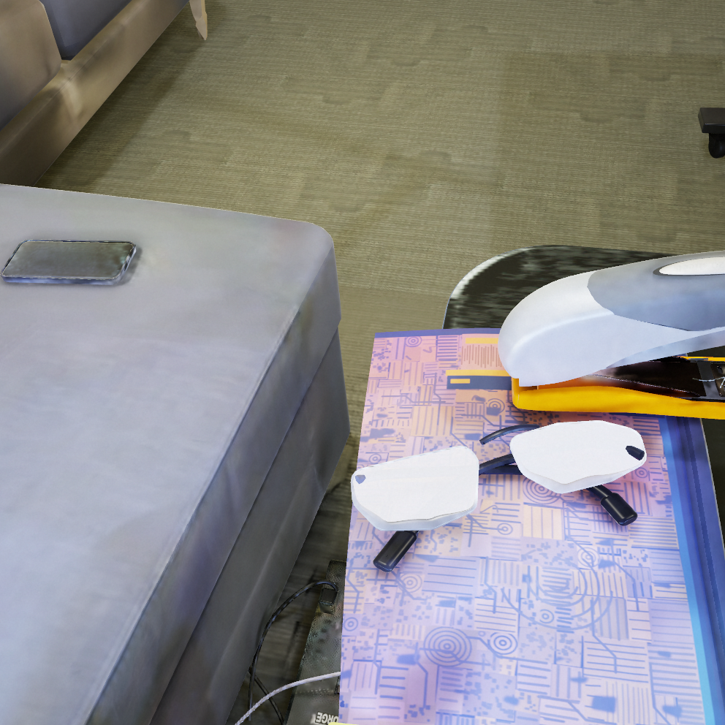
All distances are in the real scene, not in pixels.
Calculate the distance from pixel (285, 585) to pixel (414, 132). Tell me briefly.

I'd say 1.24m.

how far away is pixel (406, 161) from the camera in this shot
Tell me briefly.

1.94m.

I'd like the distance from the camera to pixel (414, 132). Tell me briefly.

2.02m, roughly.

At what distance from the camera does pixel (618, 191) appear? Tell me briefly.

It's roughly 1.81m from the lens.

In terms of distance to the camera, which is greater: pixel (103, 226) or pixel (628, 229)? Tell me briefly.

My answer is pixel (628, 229).

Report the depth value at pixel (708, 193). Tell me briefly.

Depth: 1.79m.

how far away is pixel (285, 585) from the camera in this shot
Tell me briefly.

It's 1.20m away.

